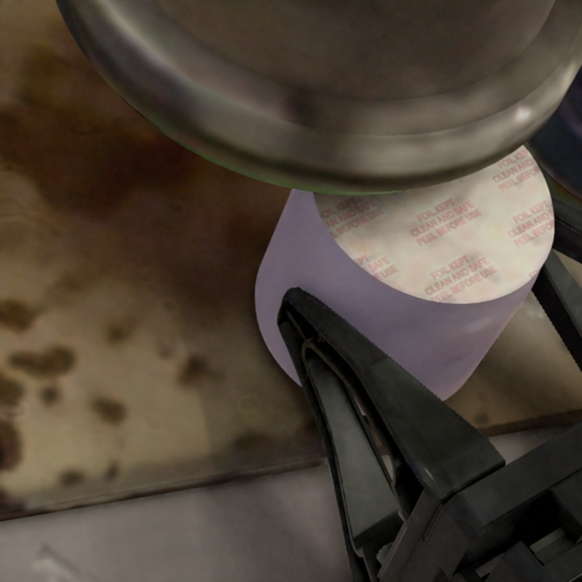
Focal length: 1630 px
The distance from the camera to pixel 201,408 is 0.417 m.
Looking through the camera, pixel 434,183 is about 0.363 m away.
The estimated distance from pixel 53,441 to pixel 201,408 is 0.039 m.
